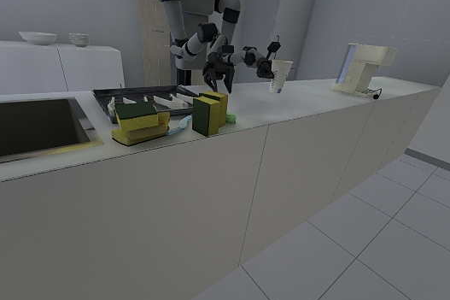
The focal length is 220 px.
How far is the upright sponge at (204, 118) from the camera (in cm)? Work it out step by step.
Actual span ≈ 10.5 cm
Edges: (203, 135), (207, 97)
Span in pixels = sqrt((207 - 203)^2 + (135 - 97)^2) = 38 px
Distance from the camera = focal length * actual span / span in pixels = 220 * 10.5 / 38 = 60.8 cm
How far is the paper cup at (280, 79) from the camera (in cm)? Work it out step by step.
Actual span ≈ 13.2 cm
Edges: (279, 93), (282, 60)
Span in pixels = sqrt((282 - 279)^2 + (93 - 60)^2) = 33 px
Distance from the camera = focal length * actual span / span in pixels = 220 * 13.2 / 33 = 88.0 cm
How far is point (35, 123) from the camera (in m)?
0.726
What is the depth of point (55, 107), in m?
0.739
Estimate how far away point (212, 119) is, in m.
0.584
